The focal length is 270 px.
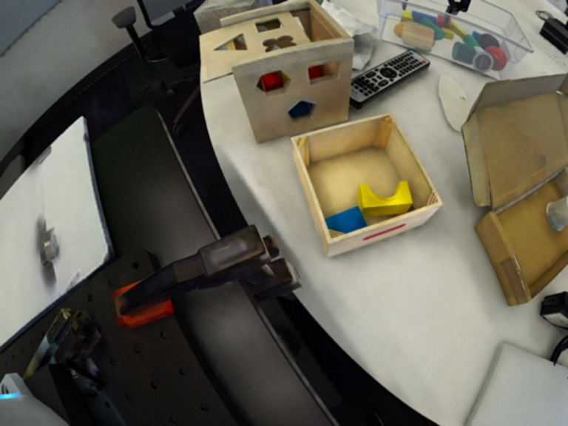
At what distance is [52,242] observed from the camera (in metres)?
0.174

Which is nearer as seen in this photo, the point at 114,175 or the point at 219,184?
the point at 114,175

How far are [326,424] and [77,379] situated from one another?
0.564 feet

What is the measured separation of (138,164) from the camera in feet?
0.676

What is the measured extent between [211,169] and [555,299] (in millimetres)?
1331

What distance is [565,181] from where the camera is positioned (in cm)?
26.8

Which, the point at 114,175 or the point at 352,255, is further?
the point at 352,255

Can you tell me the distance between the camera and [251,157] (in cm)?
37.1

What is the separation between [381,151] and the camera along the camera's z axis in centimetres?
34.5

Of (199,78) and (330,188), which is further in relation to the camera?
(199,78)

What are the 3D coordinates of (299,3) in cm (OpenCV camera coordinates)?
(2.3, -29.8, 29.8)

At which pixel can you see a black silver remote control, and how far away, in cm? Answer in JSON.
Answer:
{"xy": [396, 67], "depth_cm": 38.4}

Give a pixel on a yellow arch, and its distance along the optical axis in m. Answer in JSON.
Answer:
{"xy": [377, 203], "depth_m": 0.286}

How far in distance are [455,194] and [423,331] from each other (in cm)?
18.7

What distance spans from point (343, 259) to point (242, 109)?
0.924 ft

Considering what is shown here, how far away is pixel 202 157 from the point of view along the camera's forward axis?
131.9 centimetres

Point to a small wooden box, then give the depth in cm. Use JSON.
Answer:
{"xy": [337, 163], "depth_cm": 34.6}

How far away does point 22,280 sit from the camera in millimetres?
171

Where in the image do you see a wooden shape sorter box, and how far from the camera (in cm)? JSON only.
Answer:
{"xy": [317, 23], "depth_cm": 30.6}

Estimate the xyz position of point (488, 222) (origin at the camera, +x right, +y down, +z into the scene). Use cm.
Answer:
(24.8, 1.2, 25.7)

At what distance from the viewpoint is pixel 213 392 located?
12.5cm
